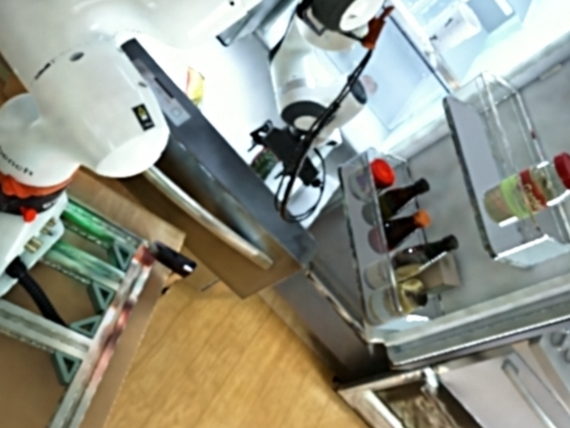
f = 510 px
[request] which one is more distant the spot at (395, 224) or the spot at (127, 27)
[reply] the spot at (395, 224)
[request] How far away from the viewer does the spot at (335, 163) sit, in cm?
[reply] 139.1cm
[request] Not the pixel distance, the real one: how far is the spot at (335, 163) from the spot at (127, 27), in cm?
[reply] 87.8cm
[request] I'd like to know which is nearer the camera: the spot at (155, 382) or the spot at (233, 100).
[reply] the spot at (233, 100)
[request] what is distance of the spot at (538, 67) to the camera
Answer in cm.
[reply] 90.1cm
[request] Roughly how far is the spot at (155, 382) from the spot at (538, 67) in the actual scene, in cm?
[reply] 137.9cm
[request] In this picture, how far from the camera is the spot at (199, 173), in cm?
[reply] 101.6cm
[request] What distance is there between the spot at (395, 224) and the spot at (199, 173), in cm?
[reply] 39.9cm
